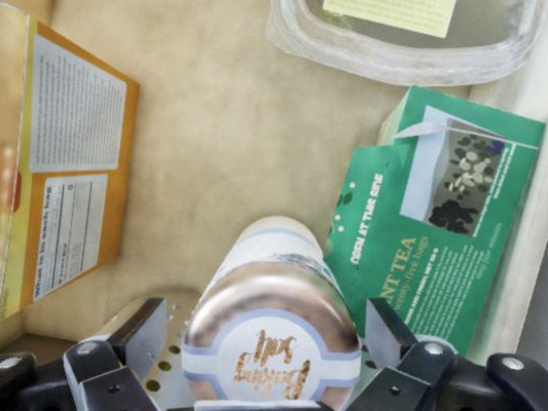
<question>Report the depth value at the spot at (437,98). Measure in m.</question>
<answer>Its depth is about 0.152 m.</answer>
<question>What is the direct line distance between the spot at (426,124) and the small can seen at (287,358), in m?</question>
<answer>roughly 0.117 m</answer>
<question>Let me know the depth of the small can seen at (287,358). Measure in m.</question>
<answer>Maybe 0.112 m.</answer>
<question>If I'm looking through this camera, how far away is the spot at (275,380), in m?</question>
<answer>That's 0.113 m.</answer>
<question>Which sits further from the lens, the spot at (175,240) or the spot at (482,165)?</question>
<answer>The spot at (175,240), by depth.</answer>
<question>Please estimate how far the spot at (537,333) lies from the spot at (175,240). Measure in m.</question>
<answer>Roughly 0.239 m in a straight line.</answer>
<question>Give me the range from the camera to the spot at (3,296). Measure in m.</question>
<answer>The camera is 0.144 m from the spot at (3,296).</answer>
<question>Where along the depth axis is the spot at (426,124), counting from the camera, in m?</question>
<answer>I'd estimate 0.149 m.</answer>
